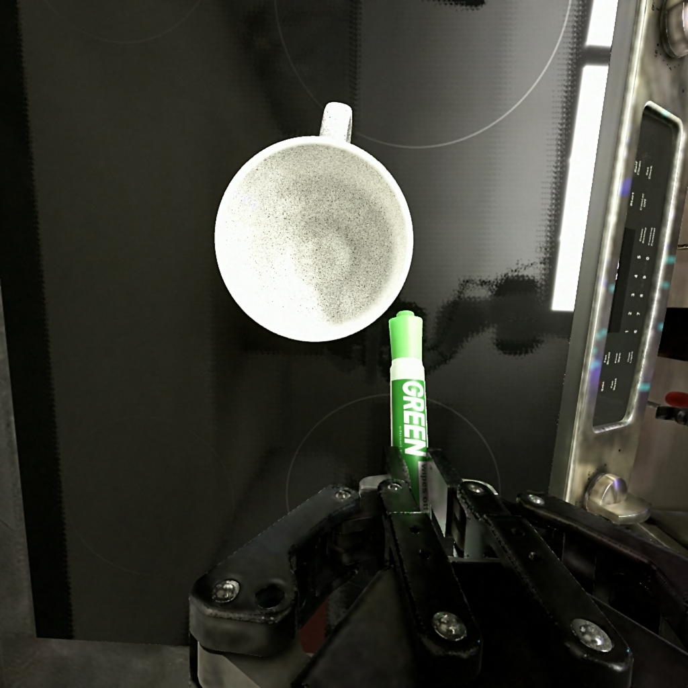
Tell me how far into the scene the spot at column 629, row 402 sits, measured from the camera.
approximately 35.0 centimetres
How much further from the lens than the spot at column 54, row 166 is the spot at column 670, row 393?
approximately 22.2 centimetres
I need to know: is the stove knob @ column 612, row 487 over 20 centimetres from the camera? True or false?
true
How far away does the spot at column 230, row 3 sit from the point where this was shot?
approximately 26.5 centimetres
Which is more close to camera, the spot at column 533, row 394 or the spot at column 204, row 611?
the spot at column 204, row 611
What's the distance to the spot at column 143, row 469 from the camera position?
approximately 32.3 centimetres
